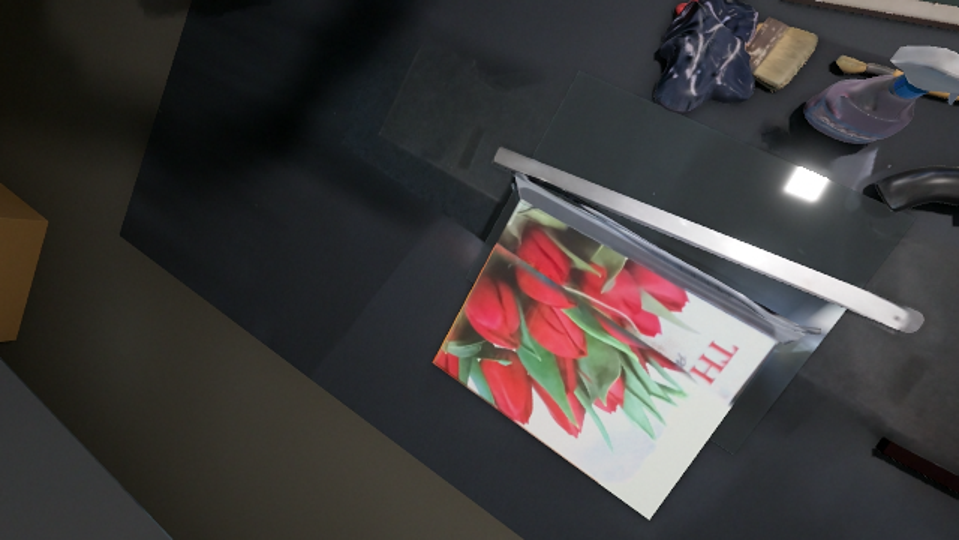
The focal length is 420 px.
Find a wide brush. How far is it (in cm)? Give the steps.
Pixel: (772, 68)
Opposite edges: (753, 40), (803, 67)
Span in pixels = sqrt((803 - 753)^2 + (67 - 40)^2) = 57 px
True span: about 7.5 cm
Depth = focal length * true span / span in pixels = 420 * 7.5 / 57 = 55.3 cm
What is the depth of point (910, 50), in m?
0.404
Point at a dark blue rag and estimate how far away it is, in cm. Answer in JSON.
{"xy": [721, 45], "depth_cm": 59.2}
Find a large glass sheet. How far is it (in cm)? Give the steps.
Pixel: (664, 152)
Opposite edges: (706, 227), (743, 142)
Span in pixels = sqrt((743 - 706)^2 + (227 - 142)^2) = 93 px
True span: about 13.1 cm
Depth = focal length * true span / span in pixels = 420 * 13.1 / 93 = 59.2 cm
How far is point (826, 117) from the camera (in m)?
0.538
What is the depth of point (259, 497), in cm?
95.7
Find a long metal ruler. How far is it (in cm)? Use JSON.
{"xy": [910, 318], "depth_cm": 55.0}
